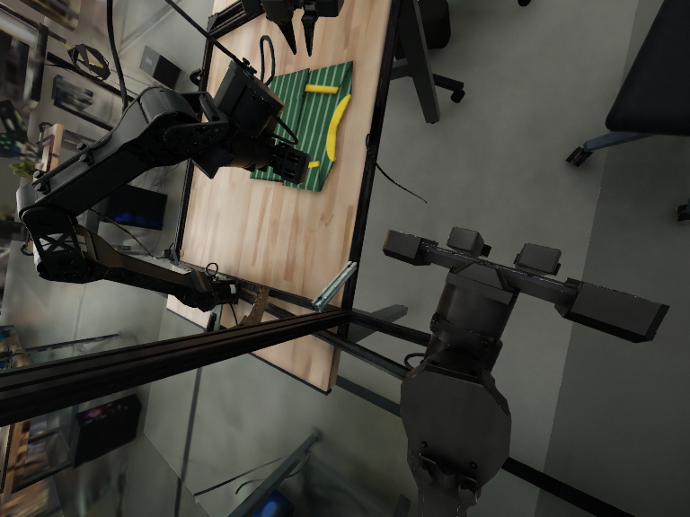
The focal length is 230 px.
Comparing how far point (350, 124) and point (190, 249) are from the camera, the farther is point (190, 249).
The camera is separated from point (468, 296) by 7.4 inches.
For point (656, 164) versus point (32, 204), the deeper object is point (656, 164).
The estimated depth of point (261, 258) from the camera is 25.8 inches.
